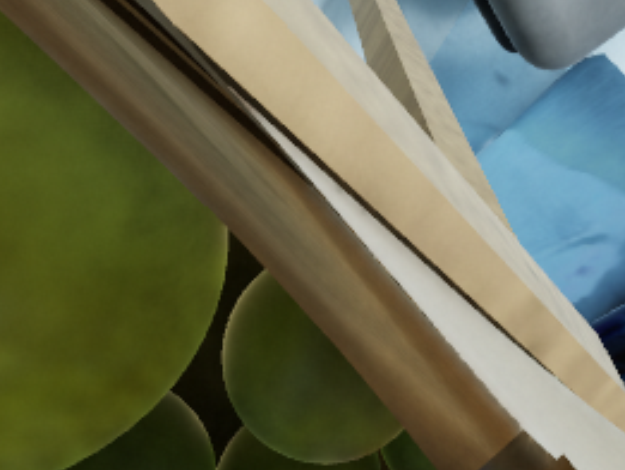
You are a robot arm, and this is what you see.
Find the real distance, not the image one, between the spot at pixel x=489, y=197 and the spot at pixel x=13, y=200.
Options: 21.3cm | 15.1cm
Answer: 21.3cm
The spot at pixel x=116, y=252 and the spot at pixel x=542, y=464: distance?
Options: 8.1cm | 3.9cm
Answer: 3.9cm
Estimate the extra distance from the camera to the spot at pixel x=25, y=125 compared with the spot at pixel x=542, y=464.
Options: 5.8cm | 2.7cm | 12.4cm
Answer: 2.7cm
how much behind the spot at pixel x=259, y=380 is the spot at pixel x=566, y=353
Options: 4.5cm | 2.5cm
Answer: 4.5cm
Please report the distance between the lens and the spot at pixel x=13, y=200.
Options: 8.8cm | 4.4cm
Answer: 4.4cm
